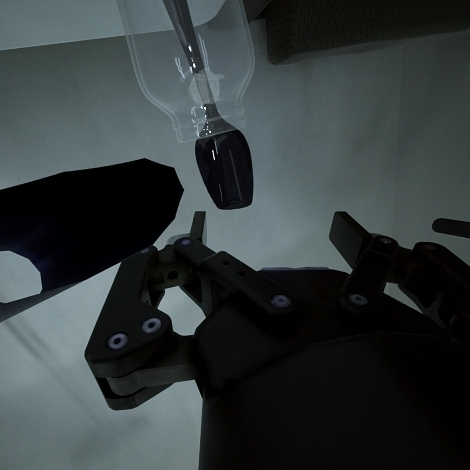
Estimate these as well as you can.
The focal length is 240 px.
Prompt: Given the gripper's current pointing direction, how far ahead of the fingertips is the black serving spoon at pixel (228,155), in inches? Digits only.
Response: 3.5

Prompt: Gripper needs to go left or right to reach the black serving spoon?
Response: left

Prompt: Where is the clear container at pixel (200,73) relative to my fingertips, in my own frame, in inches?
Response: 1.7 left, 3.4 up and 1.0 forward

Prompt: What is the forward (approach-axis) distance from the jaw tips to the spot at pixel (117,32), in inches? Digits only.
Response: 13.1

